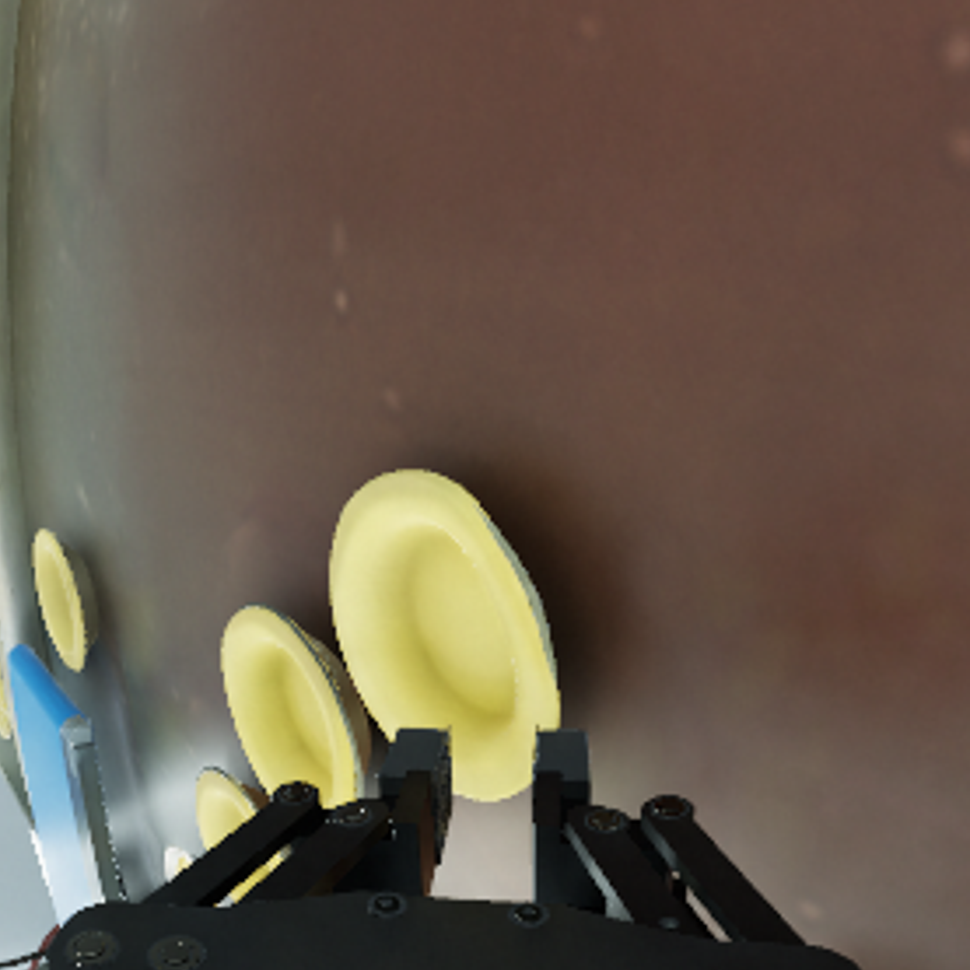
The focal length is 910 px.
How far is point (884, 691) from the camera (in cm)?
14.0
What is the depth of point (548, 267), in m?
0.18
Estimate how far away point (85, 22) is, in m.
0.35
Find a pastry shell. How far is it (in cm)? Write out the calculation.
Pixel: (442, 569)
Edges: (368, 483), (521, 788)
Apparent size = √((521 - 368)² + (788 - 483)²) = 341 px
Actual size ≈ 7.5 cm
Distance from the camera = focal length · actual size / apparent size = 910 · 7.5 / 341 = 20.0 cm
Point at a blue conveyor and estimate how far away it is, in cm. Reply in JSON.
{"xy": [47, 695], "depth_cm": 39.4}
